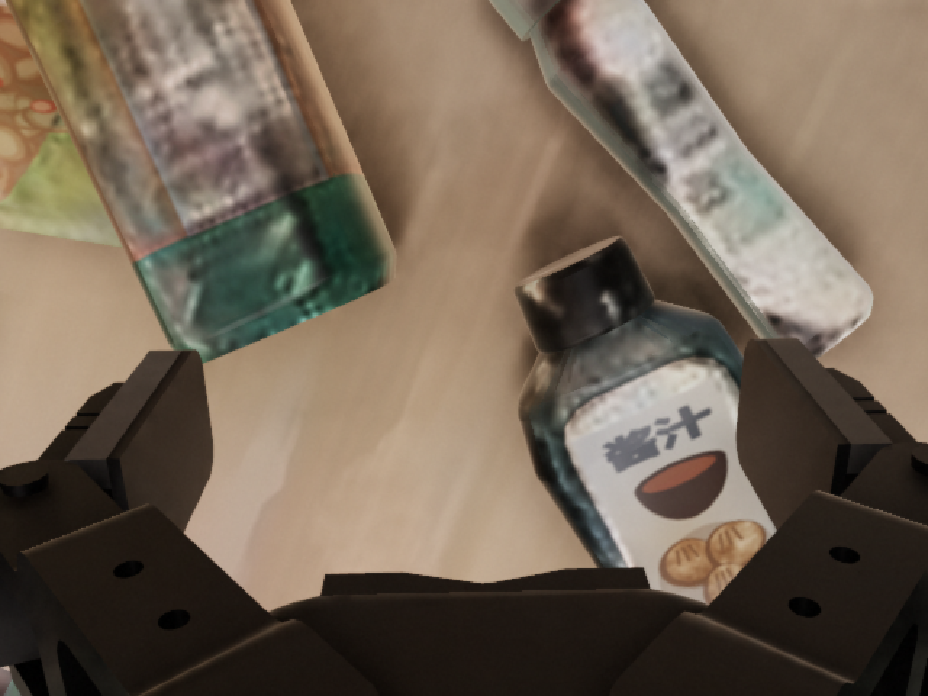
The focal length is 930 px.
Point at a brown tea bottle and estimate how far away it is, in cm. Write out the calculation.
Position in the image: (268, 200)
Edge pixels: (94, 187), (327, 87)
Size in the image = √((327 − 94)² + (187 − 87)²) = 254 px
Physical size ≈ 6.2 cm
Depth = focal length × physical size ÷ size in the image = 930 × 6.2 ÷ 254 = 22.7 cm
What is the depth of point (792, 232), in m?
0.25
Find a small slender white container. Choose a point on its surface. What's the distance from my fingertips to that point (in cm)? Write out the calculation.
Where the fingertips would meet: at (473, 384), depth ≈ 15.5 cm
Small slender white container: at (611, 54), depth ≈ 24.4 cm
Forward = object depth − fingertip depth = 24.4 − 15.5 = 8.9 cm
Right of the fingertips ≈ 3.7 cm
Down from the fingertips ≈ -8.3 cm
Distance = √(forward² + right² + down²) = √(8.9² + 3.7² + (-8.3)²) = 12.7 cm
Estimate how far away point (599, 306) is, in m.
0.24
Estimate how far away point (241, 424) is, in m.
0.29
